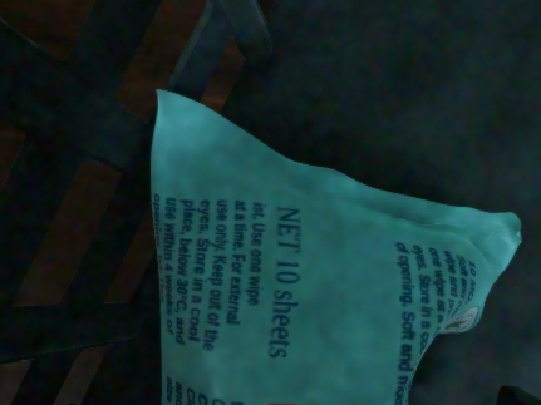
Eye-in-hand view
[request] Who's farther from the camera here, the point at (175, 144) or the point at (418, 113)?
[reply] the point at (418, 113)
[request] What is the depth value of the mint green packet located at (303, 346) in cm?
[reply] approximately 6.4 centimeters
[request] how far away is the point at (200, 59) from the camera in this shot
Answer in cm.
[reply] approximately 9.3 centimeters
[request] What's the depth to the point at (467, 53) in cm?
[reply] approximately 12.4 centimeters
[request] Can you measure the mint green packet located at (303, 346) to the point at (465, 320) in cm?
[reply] approximately 3.8 centimeters
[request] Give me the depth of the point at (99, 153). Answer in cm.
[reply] approximately 7.8 centimeters
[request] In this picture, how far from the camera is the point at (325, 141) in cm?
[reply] approximately 12.6 centimeters
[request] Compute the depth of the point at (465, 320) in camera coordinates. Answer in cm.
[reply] approximately 8.3 centimeters
